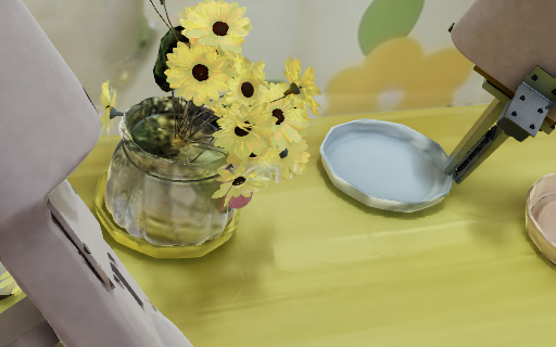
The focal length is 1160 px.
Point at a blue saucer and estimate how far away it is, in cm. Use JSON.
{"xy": [418, 163], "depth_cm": 95.2}
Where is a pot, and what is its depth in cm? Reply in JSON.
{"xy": [182, 142], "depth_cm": 79.6}
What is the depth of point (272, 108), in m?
0.716
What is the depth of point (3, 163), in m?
0.286
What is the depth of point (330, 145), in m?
0.946
